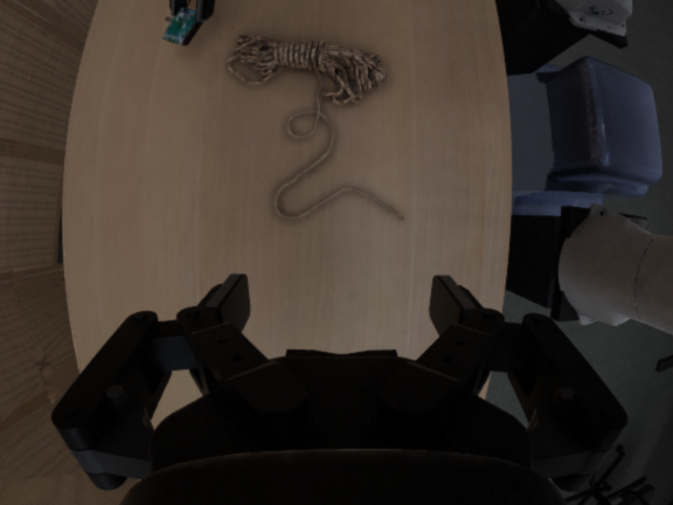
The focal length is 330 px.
What is the Euclidean distance between the surface at <82, 161> and the small green toy tank seen at <185, 20>? Reply in plain English.
Answer:
Just about 0.280 m.
Which of the surface at <99, 372> or the small green toy tank seen at <185, 20> is the shorter distance from the camera? Reply in plain English.
Answer:
That's the surface at <99, 372>.
Distance, the surface at <227, 88> to the surface at <359, 419>? Reply in plain English.
Answer:
I'd say 0.438 m.
For this image, is the camera closer to the surface at <359, 419> or not, when compared with the surface at <227, 88>?
Answer:
Yep
What's the z-distance of the surface at <82, 161> from the camera? Reply in plain English.
Answer:
Looks like 0.393 m.
